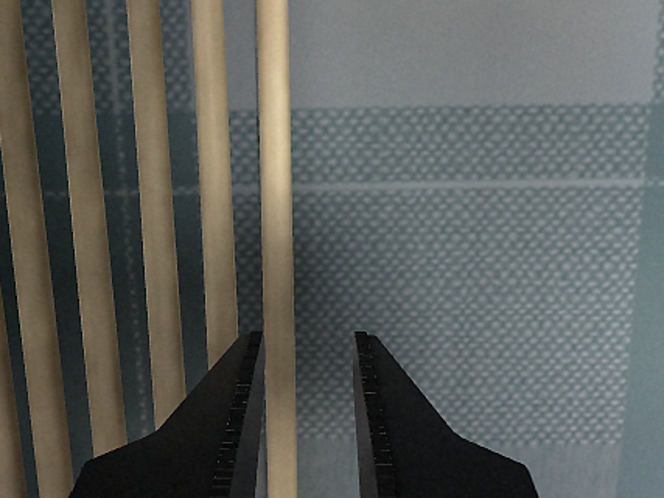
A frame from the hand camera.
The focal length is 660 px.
For the surface at 293,389 versus the surface at 188,405, closer to the camera is the surface at 188,405.
The camera sees the surface at 232,238 at a depth of 4.4 inches.
The distance from the camera to the wooden chopstick seen at 52,470 is 4.6 inches.
A string stretched from the surface at 293,389 to the wooden chopstick seen at 52,470 would measure 1.8 inches.
The surface at 61,56 sits 4.1 inches from the camera.
distance from the surface at 19,47 to the surface at 232,238 is roughly 1.8 inches
